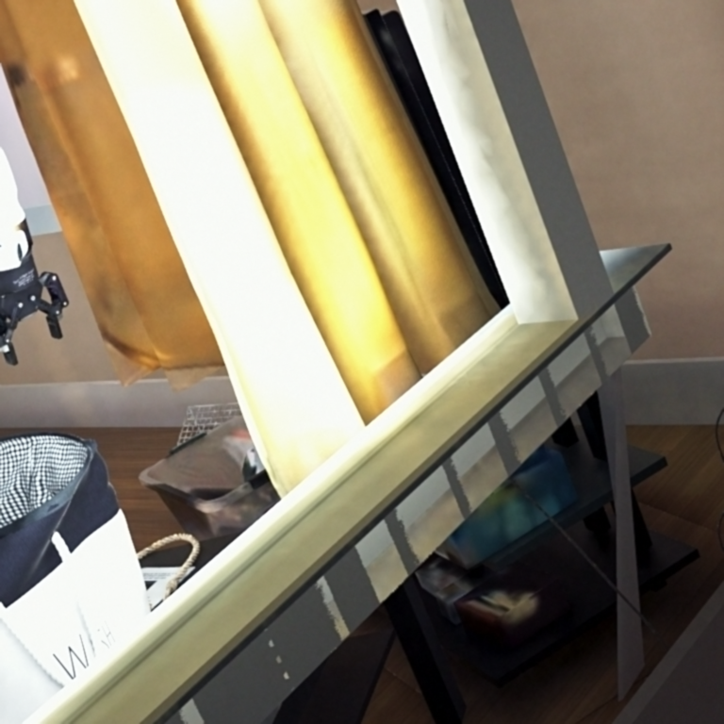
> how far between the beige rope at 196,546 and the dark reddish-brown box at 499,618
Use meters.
0.56 metres.
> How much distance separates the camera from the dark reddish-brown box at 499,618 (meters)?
2.91 metres.
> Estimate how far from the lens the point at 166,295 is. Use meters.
4.14 metres.
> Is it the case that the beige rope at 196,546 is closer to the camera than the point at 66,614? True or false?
False.
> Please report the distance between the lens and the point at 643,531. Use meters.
3.07 metres.
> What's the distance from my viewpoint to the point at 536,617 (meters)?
2.95 metres.
